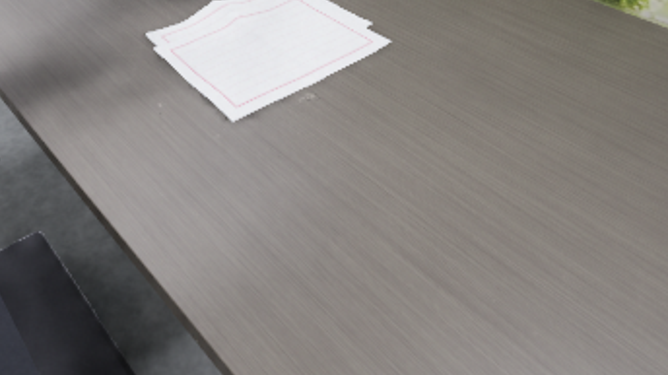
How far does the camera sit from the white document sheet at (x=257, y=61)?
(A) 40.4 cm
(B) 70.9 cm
B
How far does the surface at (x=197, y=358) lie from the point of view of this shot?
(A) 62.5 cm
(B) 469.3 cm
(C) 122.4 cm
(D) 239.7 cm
C
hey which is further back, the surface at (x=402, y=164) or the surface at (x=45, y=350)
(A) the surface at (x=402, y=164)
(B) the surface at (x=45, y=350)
B
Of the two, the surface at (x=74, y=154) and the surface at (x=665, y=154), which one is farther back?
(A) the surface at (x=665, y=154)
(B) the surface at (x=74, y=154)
A
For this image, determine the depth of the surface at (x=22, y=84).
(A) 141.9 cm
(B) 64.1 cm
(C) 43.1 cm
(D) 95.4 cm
B
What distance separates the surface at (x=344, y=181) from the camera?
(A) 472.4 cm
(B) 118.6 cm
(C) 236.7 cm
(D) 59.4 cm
D
